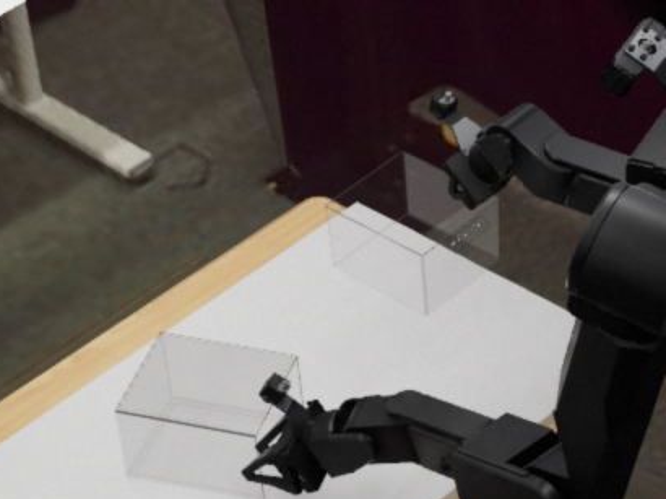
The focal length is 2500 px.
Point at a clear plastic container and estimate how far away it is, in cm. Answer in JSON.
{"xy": [392, 254], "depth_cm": 305.7}
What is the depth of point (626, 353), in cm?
244.0
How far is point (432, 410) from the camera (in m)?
2.828
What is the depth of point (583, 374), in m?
2.502
